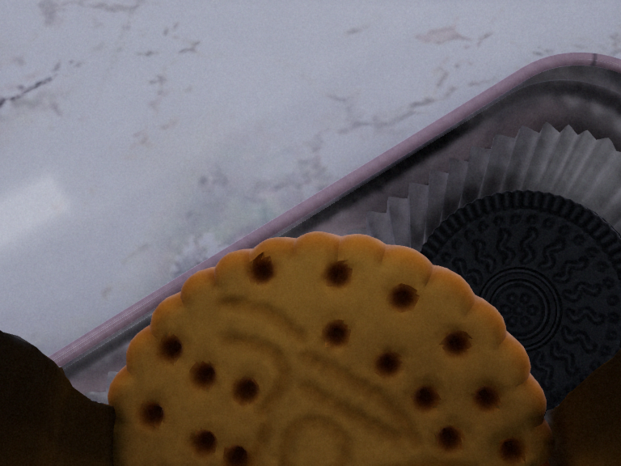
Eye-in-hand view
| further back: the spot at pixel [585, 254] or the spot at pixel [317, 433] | The spot at pixel [585, 254] |
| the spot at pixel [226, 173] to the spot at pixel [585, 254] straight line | 86 mm |
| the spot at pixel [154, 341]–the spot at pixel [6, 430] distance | 28 mm |
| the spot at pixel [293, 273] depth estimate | 90 mm |
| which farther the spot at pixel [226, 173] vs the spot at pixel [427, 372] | The spot at pixel [226, 173] |
